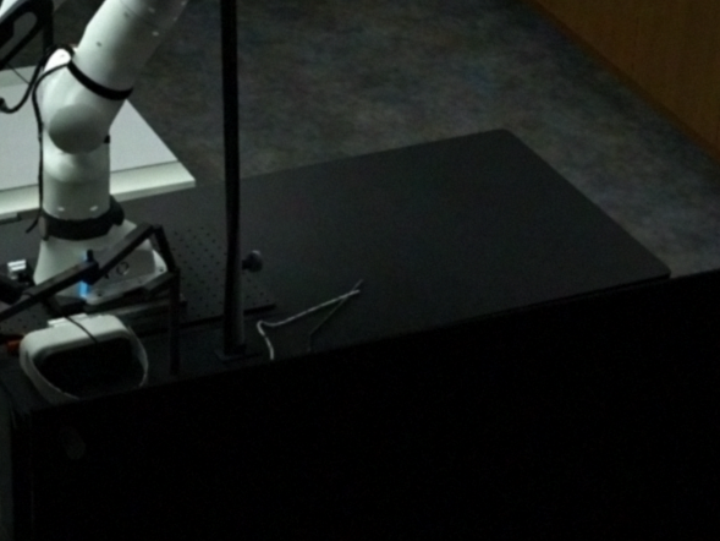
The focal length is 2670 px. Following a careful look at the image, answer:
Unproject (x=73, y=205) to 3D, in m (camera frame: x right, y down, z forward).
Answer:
(-0.466, -0.107, 4.355)

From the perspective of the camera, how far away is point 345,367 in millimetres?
2856

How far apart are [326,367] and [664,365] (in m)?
0.436

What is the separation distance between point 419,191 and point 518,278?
1.169 feet

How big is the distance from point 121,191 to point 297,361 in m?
2.837

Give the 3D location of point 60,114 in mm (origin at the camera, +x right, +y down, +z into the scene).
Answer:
(-471, -245, 4205)

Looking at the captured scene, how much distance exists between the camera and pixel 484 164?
5030 mm

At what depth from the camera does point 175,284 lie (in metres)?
4.246

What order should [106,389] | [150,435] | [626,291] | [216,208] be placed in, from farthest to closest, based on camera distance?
[216,208], [106,389], [626,291], [150,435]

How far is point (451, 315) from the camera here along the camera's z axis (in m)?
4.532

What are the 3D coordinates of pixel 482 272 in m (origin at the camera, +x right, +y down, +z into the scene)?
(0.213, 0.003, 4.666)

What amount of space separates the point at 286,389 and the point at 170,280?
55.74 inches

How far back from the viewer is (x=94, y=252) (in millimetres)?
4396

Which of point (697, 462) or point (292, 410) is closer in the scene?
point (292, 410)

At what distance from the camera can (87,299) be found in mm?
4411

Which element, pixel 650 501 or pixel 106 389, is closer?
pixel 650 501

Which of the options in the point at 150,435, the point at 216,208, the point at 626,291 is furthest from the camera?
the point at 216,208

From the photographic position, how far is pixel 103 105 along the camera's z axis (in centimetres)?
422.4

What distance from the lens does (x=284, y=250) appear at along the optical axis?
4709 mm

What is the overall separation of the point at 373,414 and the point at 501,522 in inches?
9.95

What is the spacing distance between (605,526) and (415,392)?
360 millimetres

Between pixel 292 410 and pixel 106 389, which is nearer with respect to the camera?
pixel 292 410

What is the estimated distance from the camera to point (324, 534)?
2955mm
